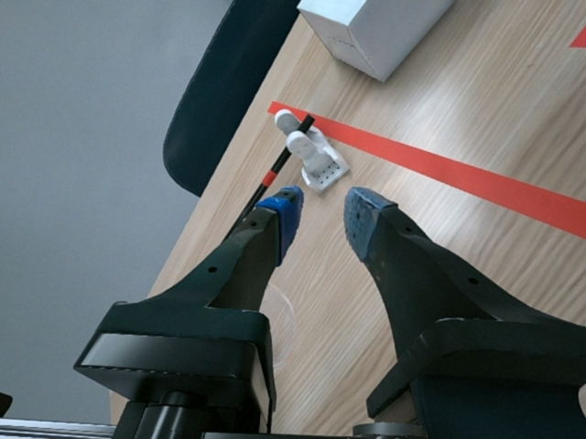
the white rod holder located at (x=315, y=170) distance from viewpoint: 11.3 in
true distance the white rod holder located at (x=315, y=170) to point (x=344, y=407): 8.9 in
point (x=344, y=407) z-depth: 8.2 in
which nearer point (x=313, y=240) or point (x=2, y=349): point (x=313, y=240)
